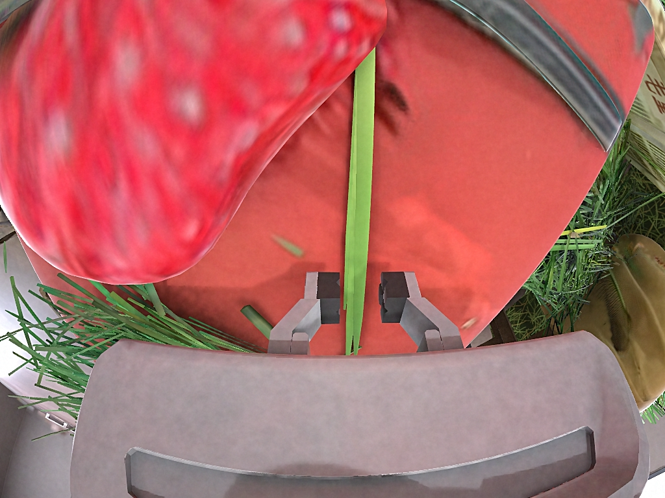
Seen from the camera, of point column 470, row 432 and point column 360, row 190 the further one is point column 360, row 190.
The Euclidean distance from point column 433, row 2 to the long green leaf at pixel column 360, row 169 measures 69 mm.
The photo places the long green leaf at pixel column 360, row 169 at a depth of 112 mm.
